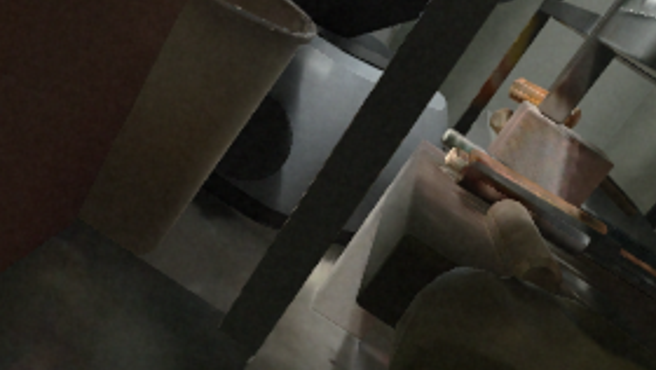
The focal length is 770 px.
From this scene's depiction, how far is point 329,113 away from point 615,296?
18.25 inches

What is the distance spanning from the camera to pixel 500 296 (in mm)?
525

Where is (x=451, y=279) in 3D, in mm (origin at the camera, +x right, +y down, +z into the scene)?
(89, 69, 563)

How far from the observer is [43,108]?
41.3 centimetres

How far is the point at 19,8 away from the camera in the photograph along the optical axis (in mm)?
326

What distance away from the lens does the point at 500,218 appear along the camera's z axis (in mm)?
823

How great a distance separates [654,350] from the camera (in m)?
0.81

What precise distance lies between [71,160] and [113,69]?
0.237ft

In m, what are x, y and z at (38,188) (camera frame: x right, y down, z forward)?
(-0.184, 0.002, 0.481)

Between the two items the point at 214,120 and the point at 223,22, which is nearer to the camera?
the point at 223,22

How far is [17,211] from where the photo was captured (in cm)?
46.9

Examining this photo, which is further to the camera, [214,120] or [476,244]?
[214,120]

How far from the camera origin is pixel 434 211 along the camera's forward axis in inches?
31.04

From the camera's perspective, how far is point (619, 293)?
3.057 feet

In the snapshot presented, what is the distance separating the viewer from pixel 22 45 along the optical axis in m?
0.35

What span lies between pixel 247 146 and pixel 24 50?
79.2cm

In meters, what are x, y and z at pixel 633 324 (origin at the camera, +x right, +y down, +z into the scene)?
(0.331, 0.152, 0.850)

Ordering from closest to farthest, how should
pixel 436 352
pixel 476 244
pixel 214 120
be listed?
pixel 436 352 < pixel 476 244 < pixel 214 120

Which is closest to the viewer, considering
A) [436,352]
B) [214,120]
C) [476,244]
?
[436,352]

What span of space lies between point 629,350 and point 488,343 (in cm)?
13.1

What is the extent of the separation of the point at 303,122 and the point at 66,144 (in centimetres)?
66.3
